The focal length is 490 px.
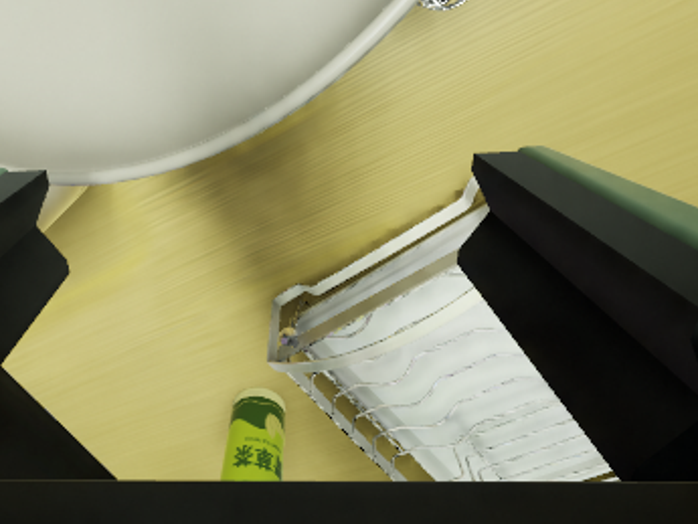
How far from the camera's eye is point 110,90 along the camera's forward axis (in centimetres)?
12.5

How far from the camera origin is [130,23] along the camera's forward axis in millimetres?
121

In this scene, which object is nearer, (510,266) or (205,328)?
(510,266)

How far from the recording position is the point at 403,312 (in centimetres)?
50.3

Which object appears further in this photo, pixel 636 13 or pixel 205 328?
pixel 205 328

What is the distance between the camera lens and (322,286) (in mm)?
467

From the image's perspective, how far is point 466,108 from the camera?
417mm

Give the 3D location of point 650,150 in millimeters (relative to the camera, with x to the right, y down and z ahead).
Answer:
(226, -89, 452)

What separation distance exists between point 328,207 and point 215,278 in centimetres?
13.6

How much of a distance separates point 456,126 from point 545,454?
403mm

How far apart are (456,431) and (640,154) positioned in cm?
33.2

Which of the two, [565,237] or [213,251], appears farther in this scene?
[213,251]

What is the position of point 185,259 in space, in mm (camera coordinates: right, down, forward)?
(-168, -2, 466)

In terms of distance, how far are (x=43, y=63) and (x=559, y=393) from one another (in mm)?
146

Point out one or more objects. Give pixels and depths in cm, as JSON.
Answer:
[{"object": "green label drink bottle", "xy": [245, 454], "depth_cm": 48.1}, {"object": "wire dish rack", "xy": [472, 298], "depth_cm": 34.9}]

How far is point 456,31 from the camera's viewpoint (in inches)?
15.18

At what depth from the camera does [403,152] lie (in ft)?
1.414

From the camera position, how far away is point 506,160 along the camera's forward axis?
8.6 cm
